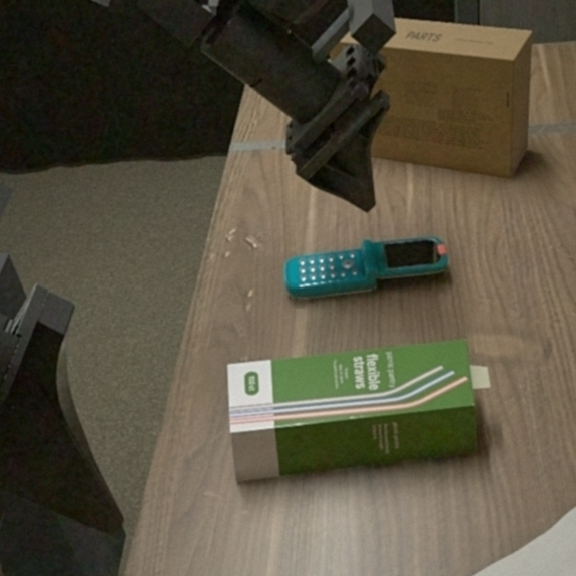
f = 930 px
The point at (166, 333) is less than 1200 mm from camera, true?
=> no
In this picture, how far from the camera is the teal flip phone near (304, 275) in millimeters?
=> 881 mm
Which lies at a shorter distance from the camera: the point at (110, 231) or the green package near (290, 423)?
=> the green package near (290, 423)
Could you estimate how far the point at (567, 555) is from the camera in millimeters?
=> 634 mm
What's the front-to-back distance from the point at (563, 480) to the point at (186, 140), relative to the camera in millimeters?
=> 2040 mm
